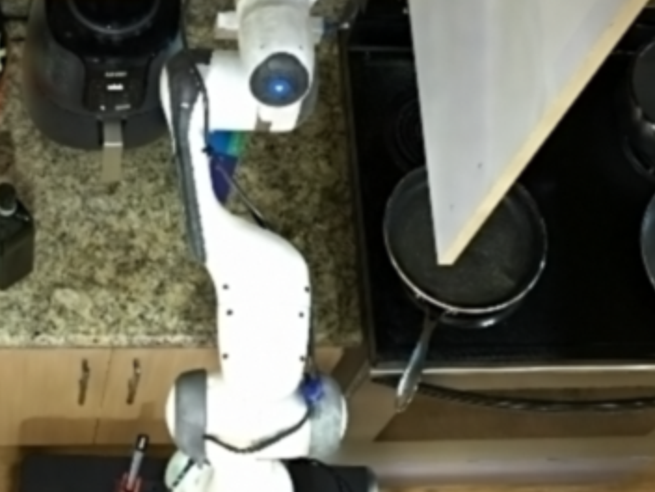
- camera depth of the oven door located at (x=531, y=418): 298cm.
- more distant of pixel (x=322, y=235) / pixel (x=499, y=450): Pixel (x=499, y=450).
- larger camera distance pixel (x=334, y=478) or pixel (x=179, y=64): Pixel (x=334, y=478).
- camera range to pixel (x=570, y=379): 275cm.
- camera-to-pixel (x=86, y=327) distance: 256cm.
